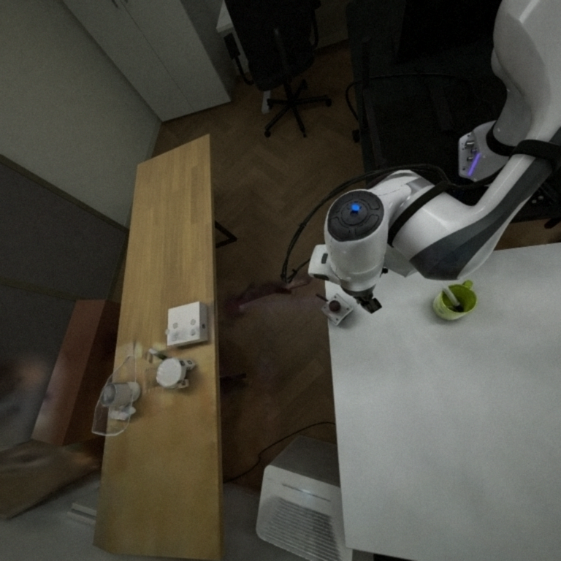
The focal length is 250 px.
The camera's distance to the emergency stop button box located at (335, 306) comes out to 778 millimetres.
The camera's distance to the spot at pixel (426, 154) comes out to 891 millimetres.
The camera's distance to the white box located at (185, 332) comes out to 1032 millimetres.
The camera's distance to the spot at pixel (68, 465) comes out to 1371 millimetres.
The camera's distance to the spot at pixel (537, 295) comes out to 713 millimetres.
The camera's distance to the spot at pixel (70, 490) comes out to 1256 millimetres.
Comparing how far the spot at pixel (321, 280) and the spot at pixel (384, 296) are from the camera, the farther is the spot at pixel (321, 280).
